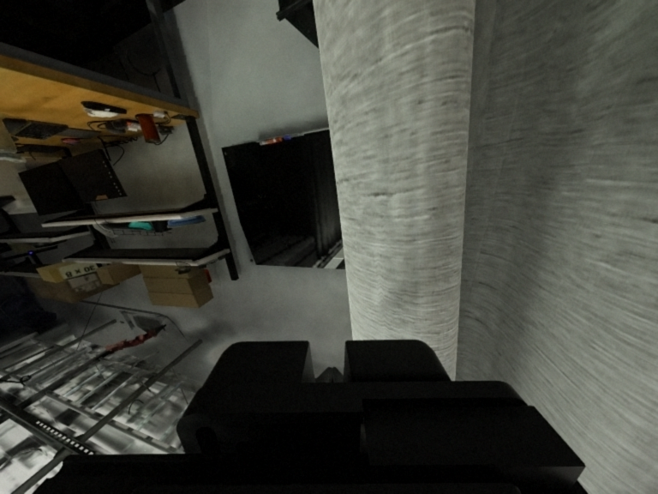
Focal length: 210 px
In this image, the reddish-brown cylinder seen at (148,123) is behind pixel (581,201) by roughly 116 cm.
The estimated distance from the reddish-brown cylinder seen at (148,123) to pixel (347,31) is 174 cm.
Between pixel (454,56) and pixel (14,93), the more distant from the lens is pixel (14,93).
